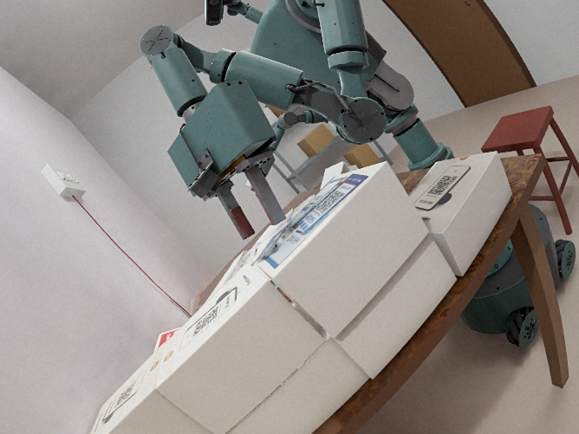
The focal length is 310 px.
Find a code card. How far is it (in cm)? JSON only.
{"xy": [303, 223], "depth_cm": 33.1}
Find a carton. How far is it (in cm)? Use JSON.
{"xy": [387, 314], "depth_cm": 31.7}
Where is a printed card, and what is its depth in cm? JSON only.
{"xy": [273, 256], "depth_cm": 32.8}
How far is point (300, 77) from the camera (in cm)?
33.9
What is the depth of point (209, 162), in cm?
33.3
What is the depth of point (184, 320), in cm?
111.4
